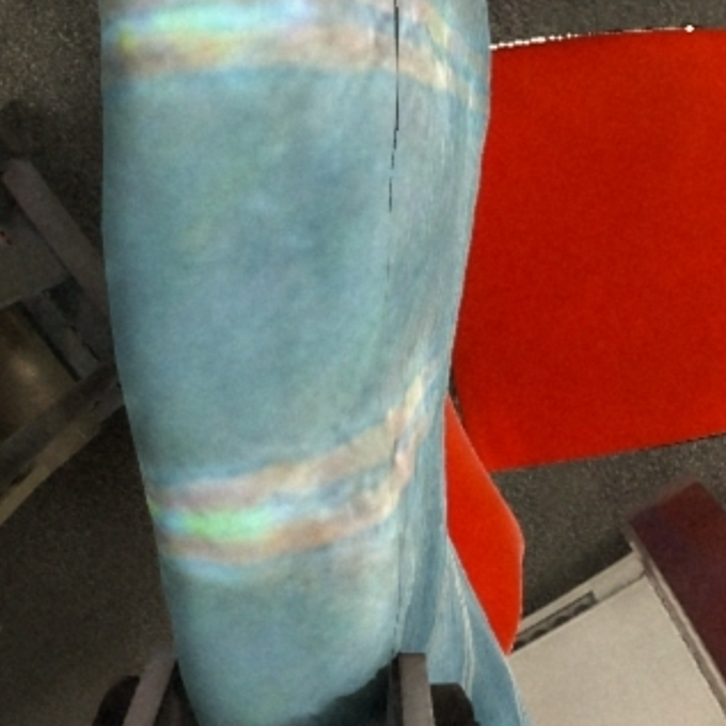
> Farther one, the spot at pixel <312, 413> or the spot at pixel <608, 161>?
spot at pixel <608, 161>
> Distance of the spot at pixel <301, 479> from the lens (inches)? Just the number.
3
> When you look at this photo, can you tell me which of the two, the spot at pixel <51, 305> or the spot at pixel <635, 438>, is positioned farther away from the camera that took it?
spot at pixel <51, 305>
